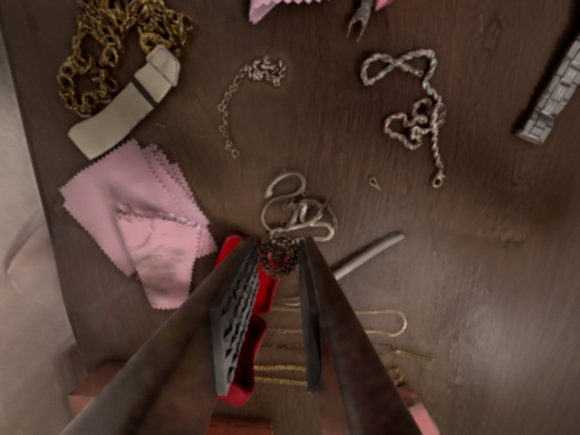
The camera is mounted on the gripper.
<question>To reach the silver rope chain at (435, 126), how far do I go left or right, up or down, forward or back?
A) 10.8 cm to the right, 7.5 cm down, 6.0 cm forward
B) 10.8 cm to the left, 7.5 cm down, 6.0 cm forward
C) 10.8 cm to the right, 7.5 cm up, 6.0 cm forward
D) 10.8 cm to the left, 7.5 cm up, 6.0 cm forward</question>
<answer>C</answer>
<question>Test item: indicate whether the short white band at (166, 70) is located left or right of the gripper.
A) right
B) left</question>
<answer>B</answer>
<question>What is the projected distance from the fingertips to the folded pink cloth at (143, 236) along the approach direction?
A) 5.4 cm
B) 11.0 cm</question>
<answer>A</answer>
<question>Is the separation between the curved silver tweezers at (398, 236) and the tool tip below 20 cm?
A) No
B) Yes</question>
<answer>B</answer>
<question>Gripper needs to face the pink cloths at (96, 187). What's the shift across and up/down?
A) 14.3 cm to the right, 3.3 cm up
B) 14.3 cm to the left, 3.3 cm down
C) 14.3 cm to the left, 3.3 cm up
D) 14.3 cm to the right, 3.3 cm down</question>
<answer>C</answer>
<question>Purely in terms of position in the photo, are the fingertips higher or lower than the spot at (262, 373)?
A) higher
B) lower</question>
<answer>A</answer>
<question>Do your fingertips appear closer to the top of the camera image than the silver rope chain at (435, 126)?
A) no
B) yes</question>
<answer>A</answer>
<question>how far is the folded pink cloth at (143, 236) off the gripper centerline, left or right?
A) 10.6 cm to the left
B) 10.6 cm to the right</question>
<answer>A</answer>
